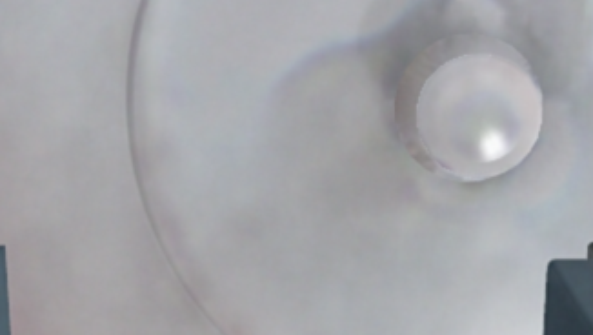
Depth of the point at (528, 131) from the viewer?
~13.6 centimeters

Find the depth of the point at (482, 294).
~15.0 centimeters

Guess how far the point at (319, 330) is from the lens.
~15.2 centimeters

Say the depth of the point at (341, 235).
~14.9 centimeters

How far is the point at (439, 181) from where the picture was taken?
~14.8 centimeters

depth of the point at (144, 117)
~14.9 centimeters

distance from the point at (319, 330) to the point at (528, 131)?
~3.5 centimeters

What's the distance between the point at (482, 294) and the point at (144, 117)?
~4.4 centimeters

